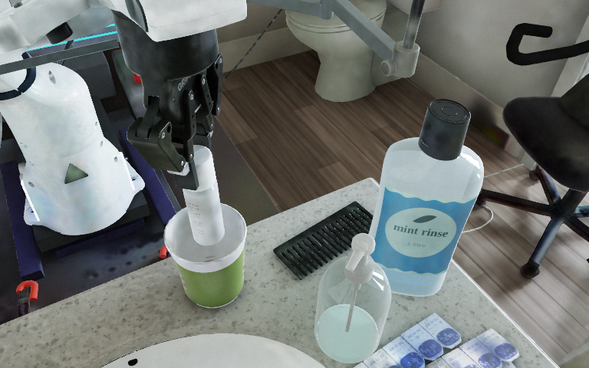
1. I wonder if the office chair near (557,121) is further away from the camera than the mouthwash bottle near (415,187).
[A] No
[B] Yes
B
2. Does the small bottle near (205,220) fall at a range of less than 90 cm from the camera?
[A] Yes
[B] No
A
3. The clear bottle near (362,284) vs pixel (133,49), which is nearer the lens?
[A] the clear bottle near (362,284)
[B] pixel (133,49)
B
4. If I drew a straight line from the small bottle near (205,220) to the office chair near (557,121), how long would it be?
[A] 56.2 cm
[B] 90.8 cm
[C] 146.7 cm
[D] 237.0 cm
C
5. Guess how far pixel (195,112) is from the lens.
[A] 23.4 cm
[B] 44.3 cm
B
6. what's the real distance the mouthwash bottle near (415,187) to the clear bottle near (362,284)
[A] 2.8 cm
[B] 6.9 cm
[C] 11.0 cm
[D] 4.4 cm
C
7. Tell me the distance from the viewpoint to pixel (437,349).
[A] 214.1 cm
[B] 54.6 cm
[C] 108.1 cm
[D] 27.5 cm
B
